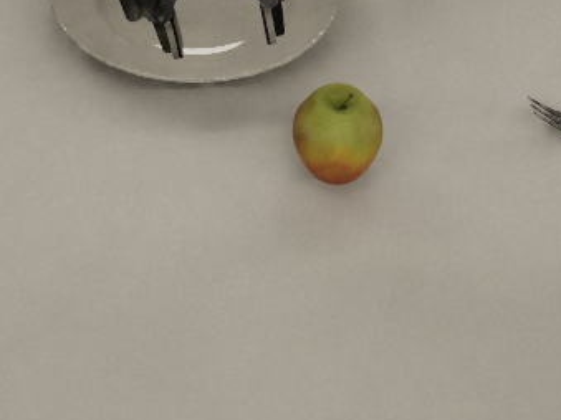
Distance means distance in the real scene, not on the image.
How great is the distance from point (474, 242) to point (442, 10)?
278 millimetres

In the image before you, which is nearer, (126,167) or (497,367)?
(497,367)

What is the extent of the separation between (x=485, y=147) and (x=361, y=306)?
0.650 feet

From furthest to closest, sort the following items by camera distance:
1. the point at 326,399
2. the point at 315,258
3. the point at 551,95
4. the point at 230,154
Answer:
the point at 551,95 > the point at 230,154 > the point at 315,258 > the point at 326,399

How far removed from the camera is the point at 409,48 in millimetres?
1100

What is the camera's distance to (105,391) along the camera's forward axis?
2.765 ft

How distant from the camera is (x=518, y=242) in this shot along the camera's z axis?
95.2cm

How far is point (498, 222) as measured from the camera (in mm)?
965

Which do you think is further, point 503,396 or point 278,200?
point 278,200

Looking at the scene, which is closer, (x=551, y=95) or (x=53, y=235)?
(x=53, y=235)

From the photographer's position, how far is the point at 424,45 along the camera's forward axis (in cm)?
110.4

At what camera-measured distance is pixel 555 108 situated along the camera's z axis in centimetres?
105.6

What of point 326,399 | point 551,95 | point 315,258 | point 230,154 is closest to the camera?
point 326,399

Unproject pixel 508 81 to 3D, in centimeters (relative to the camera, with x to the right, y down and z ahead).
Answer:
(19.4, -10.9, 107.6)

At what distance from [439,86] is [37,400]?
17.36 inches

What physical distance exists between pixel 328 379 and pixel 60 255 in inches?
8.61

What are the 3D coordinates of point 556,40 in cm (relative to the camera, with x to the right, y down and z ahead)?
(24.3, -15.0, 111.7)

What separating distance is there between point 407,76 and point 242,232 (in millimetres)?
229

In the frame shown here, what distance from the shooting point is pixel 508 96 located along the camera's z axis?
106.3 cm

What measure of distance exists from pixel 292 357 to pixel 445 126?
269 millimetres

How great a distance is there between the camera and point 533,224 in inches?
38.00

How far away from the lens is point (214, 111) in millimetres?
1034

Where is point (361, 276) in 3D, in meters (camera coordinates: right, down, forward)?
(0.059, 0.049, 0.921)
